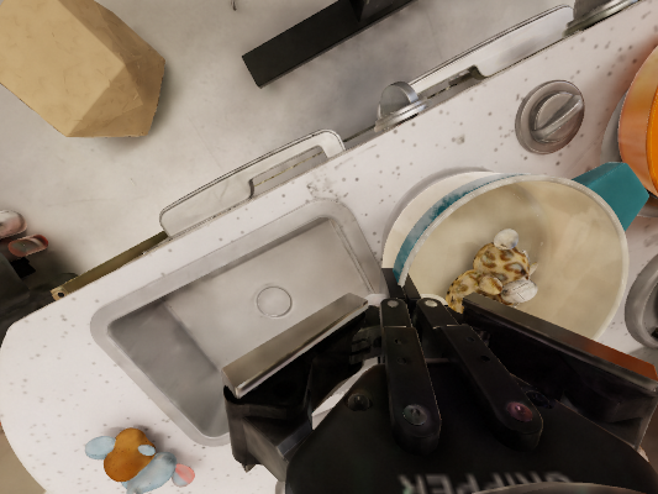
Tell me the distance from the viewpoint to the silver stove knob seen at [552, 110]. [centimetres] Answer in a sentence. Along the camera's viewing axis, the silver stove knob seen at [552, 110] is 21.1 cm out.
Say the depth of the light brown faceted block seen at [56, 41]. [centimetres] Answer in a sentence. The light brown faceted block seen at [56, 41] sits 53.9 cm from the camera.
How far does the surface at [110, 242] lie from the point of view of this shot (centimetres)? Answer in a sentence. Relative to the camera, the surface at [110, 242] sits at a depth of 84.3 cm.
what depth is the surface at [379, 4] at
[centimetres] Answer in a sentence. Looking through the camera, the surface at [379, 4] is about 58.0 cm away.
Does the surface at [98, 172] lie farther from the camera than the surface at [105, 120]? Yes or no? Yes.
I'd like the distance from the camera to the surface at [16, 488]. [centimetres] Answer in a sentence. The surface at [16, 488] has a depth from the camera of 76.7 cm.
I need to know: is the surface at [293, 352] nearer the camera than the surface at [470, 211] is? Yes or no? Yes.
